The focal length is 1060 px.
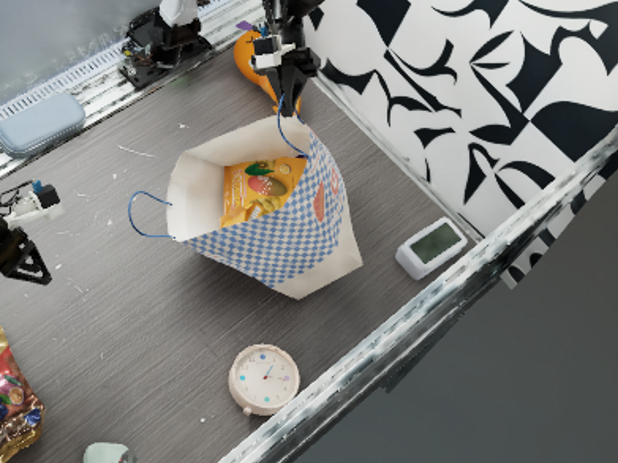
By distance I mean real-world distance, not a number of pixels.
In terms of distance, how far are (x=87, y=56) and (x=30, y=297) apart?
566 mm

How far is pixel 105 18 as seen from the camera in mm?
2232

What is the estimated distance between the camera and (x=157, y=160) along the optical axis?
2.094 m

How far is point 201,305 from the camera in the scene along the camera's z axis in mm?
1960

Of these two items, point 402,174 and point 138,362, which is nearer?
point 138,362

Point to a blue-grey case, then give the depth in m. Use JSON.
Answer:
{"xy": [57, 117], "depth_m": 2.025}

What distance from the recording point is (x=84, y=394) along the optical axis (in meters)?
1.809

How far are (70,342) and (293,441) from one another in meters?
0.453

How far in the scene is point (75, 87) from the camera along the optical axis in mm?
2113

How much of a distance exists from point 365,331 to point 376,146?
0.441m

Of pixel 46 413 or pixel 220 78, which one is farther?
pixel 220 78

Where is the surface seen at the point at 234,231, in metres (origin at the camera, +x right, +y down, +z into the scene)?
(-0.128, 0.000, 1.815)

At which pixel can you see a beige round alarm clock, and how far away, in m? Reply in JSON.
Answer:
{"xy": [261, 381], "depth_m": 1.884}

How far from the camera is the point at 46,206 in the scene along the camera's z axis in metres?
1.610

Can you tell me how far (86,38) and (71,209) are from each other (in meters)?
0.414

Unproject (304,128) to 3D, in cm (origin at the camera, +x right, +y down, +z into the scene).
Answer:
(-0.9, -18.1, 187.4)

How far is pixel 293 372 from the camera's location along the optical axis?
6.266 ft

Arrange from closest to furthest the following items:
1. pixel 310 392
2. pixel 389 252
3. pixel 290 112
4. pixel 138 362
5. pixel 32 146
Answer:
pixel 310 392 < pixel 290 112 < pixel 138 362 < pixel 32 146 < pixel 389 252

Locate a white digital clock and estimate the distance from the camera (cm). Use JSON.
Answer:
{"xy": [424, 244], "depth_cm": 211.5}

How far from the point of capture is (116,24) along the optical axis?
223.2cm
